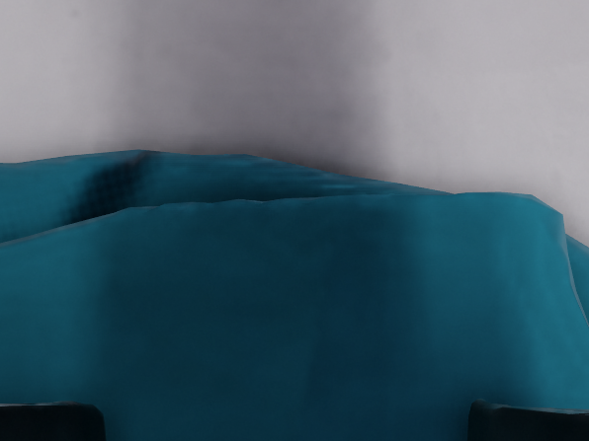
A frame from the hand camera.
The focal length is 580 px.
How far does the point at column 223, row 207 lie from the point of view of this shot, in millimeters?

112 mm.

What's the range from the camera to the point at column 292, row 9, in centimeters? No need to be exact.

14 cm.

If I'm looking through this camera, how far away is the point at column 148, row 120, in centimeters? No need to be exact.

14 cm.

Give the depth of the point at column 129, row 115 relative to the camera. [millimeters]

137 mm.

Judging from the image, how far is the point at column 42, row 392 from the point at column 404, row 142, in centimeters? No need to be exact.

9 cm.

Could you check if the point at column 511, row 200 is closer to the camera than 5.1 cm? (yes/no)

No.

